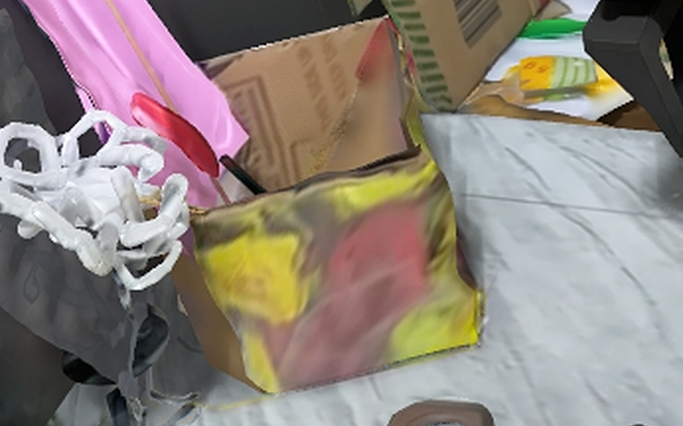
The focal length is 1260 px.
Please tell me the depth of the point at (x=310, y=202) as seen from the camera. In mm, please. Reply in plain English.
483 mm from the camera.
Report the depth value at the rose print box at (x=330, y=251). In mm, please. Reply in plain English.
Maybe 499 mm.
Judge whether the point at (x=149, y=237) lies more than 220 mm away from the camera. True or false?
True
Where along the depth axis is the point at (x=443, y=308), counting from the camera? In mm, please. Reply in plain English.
The point at (x=443, y=308) sits about 526 mm away.
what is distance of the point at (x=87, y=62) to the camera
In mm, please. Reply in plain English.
The point at (x=87, y=62) sits about 492 mm away.
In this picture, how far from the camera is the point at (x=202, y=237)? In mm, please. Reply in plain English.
Somewhere near 486 mm.
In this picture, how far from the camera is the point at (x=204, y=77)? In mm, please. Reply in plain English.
That's 560 mm.
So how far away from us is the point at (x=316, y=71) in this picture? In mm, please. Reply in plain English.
The camera is 566 mm from the point at (x=316, y=71).
